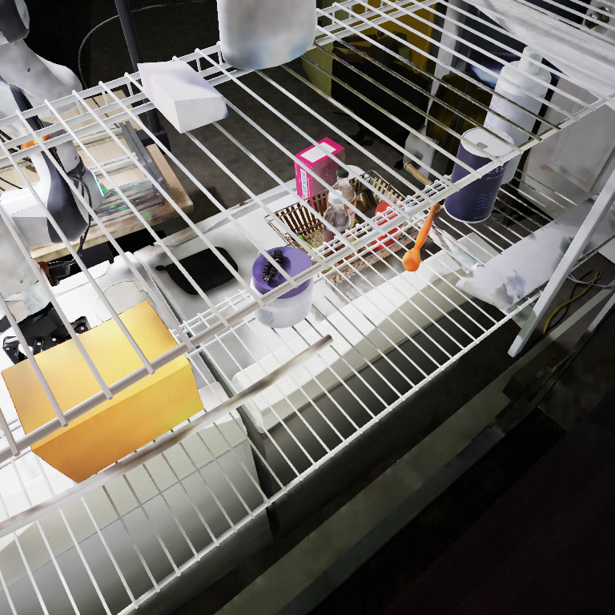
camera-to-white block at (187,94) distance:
16 inches
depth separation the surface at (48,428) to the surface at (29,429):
10 inches
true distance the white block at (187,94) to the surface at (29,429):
15 inches
